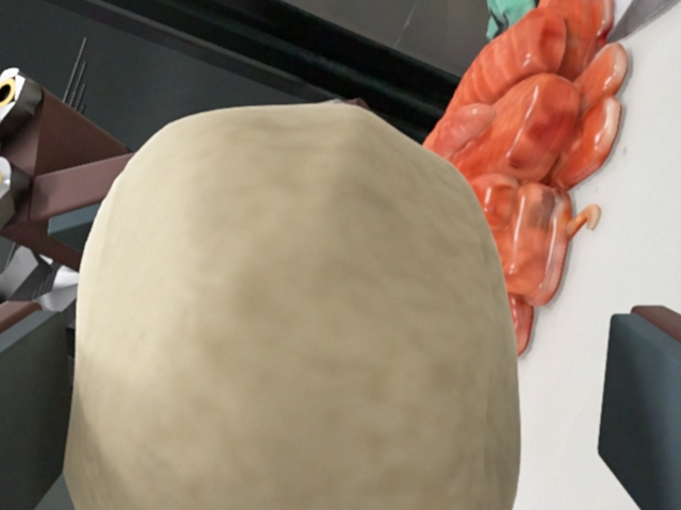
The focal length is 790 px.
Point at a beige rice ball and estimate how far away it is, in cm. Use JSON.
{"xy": [308, 274], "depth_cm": 7.8}
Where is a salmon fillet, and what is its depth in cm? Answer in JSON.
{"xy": [531, 111], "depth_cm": 41.0}
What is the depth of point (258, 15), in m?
1.06
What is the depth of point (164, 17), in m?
1.02
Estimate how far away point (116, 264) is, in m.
0.09
